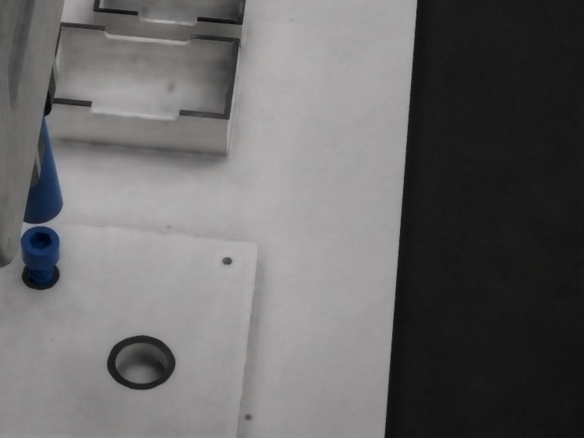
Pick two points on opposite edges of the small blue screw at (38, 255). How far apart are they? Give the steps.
Physical size ≈ 1.3 cm
Endpoints: (21, 255), (59, 255)
Size in the image = 59 − 21 = 38 px
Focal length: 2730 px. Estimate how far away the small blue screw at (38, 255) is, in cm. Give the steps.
Distance = focal length × physical size / size in the image = 2730 × 1.3 / 38 = 93.4 cm
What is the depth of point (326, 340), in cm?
90.8
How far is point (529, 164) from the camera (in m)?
0.969
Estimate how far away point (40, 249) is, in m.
0.906
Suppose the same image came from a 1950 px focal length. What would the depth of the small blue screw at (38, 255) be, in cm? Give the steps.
Distance = focal length × physical size / size in the image = 1950 × 1.3 / 38 = 66.7 cm
